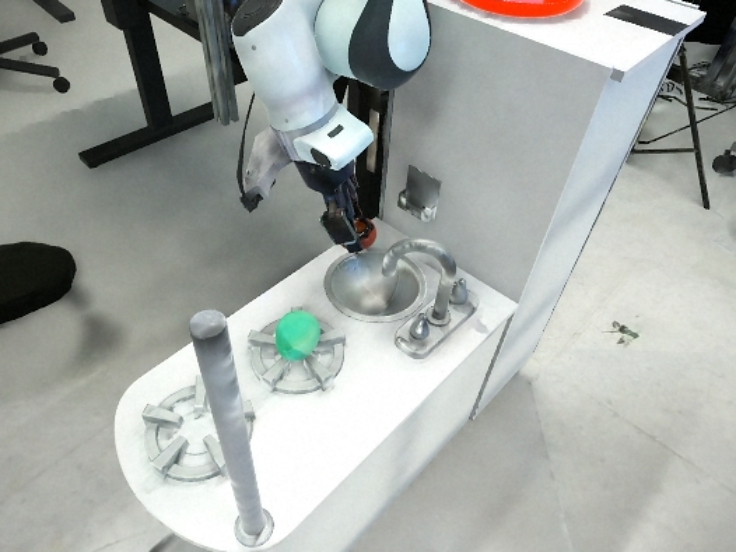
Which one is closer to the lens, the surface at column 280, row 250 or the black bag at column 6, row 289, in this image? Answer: It's the black bag at column 6, row 289.
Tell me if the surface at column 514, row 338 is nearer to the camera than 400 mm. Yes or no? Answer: No.
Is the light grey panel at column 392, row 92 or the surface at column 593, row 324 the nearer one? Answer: The light grey panel at column 392, row 92 is closest.
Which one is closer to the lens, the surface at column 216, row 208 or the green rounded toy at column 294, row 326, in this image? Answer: The green rounded toy at column 294, row 326, by the look of it.
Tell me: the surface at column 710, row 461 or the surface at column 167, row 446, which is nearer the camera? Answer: The surface at column 167, row 446, I think.
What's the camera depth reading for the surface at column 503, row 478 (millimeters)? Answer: I'd estimate 1138 mm.
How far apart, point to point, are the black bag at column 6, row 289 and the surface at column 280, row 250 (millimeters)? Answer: 690 mm
